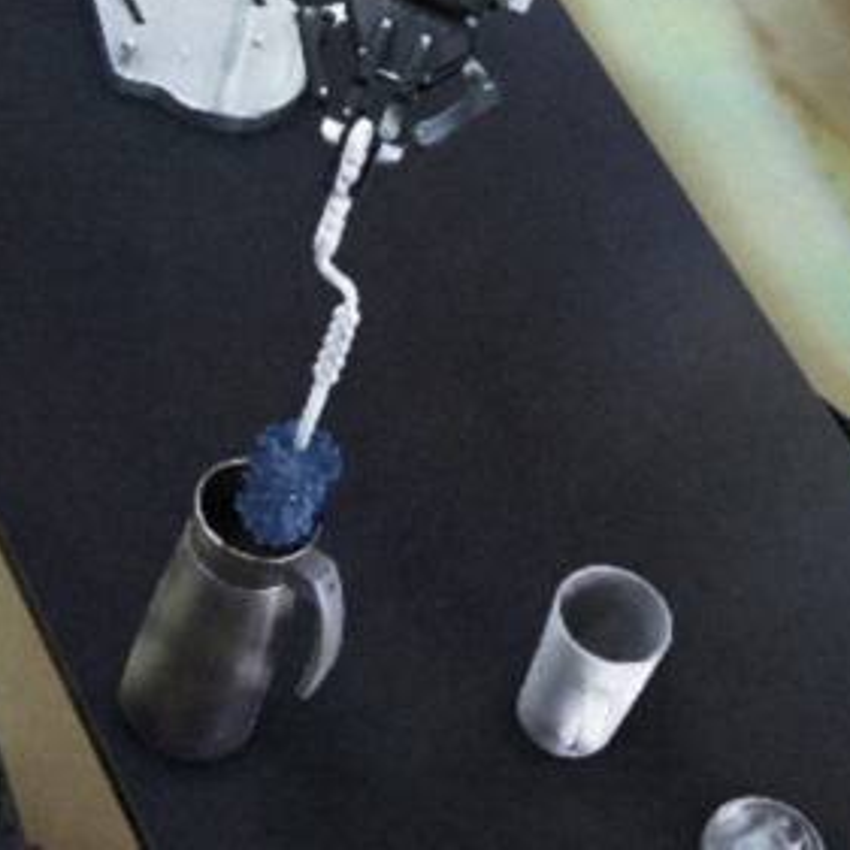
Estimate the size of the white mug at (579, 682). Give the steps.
Real size: about 14.5 cm
Edges: (546, 749), (634, 574)
Size in pixels = sqrt((634 - 546)^2 + (749 - 574)^2) = 196 px
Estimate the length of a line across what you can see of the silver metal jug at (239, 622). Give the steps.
Real size: about 12.6 cm
Edges: (157, 588), (332, 660)
Size in pixels = sqrt((332 - 157)^2 + (660 - 588)^2) = 189 px
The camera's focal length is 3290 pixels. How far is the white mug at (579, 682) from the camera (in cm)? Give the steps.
Depth = focal length * real size / size in pixels = 3290 * 14.5 / 196 = 243.4 cm
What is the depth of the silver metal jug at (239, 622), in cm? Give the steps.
Depth = focal length * real size / size in pixels = 3290 * 12.6 / 189 = 219.3 cm
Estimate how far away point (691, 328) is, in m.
2.667
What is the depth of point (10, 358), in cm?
245.9
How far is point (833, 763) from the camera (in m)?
2.402
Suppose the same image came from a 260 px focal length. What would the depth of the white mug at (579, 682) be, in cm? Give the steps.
Depth = focal length * real size / size in pixels = 260 * 14.5 / 196 = 19.2 cm
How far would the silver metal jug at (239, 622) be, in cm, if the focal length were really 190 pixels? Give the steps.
Depth = focal length * real size / size in pixels = 190 * 12.6 / 189 = 12.7 cm
